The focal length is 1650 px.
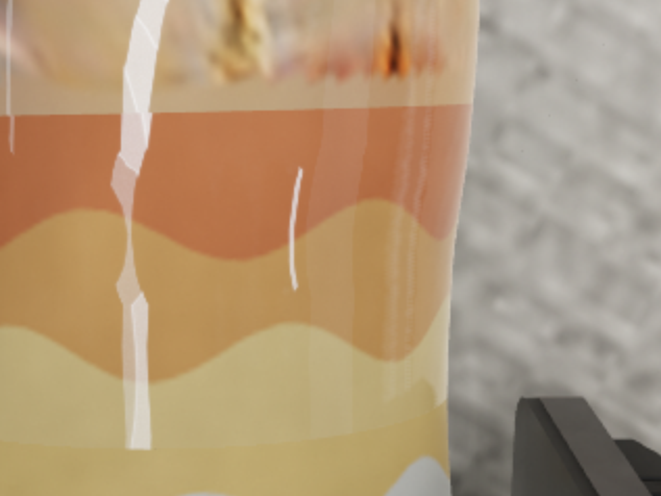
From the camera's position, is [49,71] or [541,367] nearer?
[49,71]

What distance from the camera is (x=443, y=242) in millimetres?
175

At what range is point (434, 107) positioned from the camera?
0.548ft

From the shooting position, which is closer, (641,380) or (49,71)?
(49,71)

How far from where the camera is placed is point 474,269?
8.86 inches

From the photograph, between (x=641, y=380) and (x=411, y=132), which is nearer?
(x=411, y=132)

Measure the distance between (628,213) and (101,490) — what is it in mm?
96

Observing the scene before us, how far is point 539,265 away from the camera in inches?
8.89

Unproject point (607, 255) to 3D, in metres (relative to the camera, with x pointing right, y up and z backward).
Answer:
(0.037, -0.001, -0.227)

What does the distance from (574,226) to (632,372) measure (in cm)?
2.1

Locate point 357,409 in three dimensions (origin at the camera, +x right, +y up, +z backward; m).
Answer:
(0.003, -0.016, -0.165)

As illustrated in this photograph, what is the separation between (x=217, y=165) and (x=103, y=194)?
0.01m

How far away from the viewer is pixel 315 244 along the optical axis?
159mm

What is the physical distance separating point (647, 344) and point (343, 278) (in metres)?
0.08

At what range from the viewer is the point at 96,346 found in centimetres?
15.7

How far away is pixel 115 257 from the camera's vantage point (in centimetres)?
15.5

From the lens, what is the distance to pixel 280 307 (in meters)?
0.16
